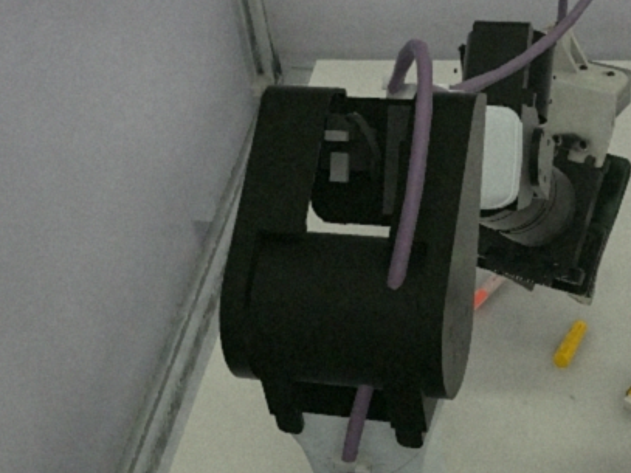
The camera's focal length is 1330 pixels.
What's the z-distance of the yellow pen cap @ (565, 360) from the camera (mm)? Just the number. -> 1003
Does the camera see the point at (236, 120) at a greater distance than the point at (115, 441)? Reply YES or NO. -> YES.
What is the distance between the camera and the point at (189, 320) (mm)? Just the number. -> 1185
Give me the depth of the point at (408, 211). I need it in mm. Just the number. -> 497
Depth to the point at (589, 419), please. I need it in mm. Just the number. -> 969
